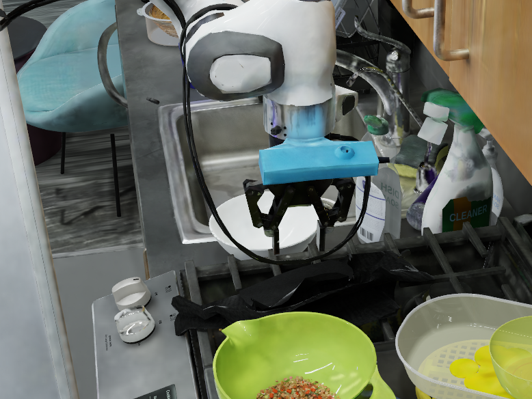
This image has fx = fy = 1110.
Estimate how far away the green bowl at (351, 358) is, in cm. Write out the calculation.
Real size ≈ 19.3 cm
Edges: (213, 374), (379, 374)
Size in pixels = 379 − 213 = 166 px
Depth = focal length × real size / size in pixels = 1110 × 19.3 / 166 = 129.1 cm
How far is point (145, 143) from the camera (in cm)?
216.4
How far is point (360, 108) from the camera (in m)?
2.213
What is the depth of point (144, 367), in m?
1.465
